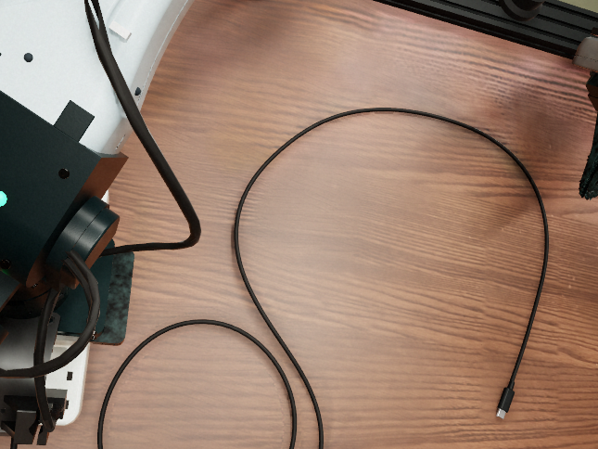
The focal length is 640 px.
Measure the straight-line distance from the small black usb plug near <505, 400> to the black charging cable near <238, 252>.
303 mm
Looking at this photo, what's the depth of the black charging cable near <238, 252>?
589 mm
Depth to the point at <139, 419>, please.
537 mm
